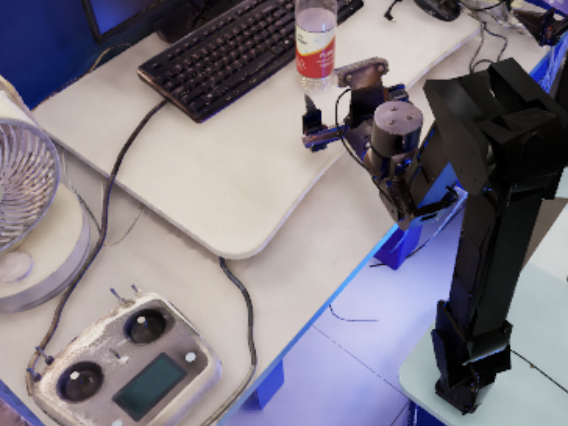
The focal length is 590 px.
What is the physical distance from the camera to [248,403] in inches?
58.09

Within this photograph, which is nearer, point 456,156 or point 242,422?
point 456,156

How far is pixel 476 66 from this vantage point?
3.649ft

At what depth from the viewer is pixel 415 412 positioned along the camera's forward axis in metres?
1.295

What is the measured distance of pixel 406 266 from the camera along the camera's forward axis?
169.6 centimetres

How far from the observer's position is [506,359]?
65.7 centimetres

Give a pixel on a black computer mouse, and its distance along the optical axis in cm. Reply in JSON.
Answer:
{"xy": [434, 5], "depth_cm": 109.0}

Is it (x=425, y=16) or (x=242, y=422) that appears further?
(x=242, y=422)

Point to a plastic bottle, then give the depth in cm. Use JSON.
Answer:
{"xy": [320, 66], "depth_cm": 93.8}

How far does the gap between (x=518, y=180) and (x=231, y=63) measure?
2.165 ft

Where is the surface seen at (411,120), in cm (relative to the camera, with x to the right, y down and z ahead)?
(15.1, -10.9, 68.5)

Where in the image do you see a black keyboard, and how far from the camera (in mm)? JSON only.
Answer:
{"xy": [184, 72], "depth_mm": 983}

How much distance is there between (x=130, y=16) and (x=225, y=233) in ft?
1.152

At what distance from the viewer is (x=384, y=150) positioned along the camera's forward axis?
2.296ft

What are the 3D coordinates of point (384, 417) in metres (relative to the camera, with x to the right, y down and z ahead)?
(0.249, 0.503, 1.438)

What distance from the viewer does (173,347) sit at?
2.396 feet

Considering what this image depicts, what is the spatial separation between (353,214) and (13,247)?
48.1cm

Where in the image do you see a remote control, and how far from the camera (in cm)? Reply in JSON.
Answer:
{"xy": [133, 408], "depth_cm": 68.3}

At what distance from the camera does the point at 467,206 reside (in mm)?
525

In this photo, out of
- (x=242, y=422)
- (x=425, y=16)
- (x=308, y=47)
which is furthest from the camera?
(x=242, y=422)

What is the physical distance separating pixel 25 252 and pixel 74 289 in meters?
0.081
